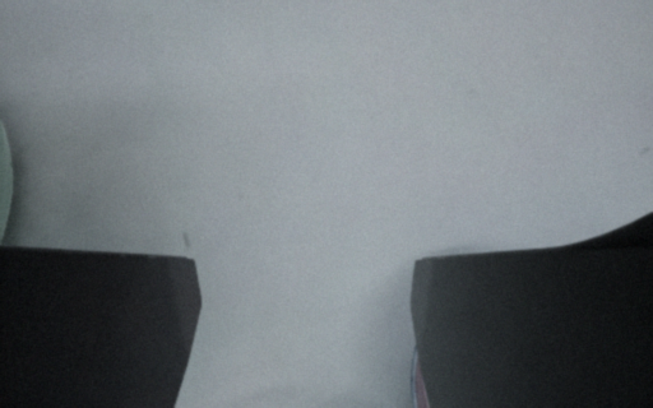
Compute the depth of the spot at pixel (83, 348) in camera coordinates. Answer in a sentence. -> The camera is 63 mm from the spot at pixel (83, 348).
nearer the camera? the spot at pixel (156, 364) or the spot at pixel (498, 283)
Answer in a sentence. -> The spot at pixel (498, 283) is nearer.
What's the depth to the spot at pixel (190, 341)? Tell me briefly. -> About 105 mm.
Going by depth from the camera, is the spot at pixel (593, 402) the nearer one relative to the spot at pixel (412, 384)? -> yes
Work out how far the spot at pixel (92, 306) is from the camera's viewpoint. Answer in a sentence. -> It's about 64 mm away.
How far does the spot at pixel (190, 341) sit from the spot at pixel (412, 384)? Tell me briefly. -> Around 169 mm, point to point.
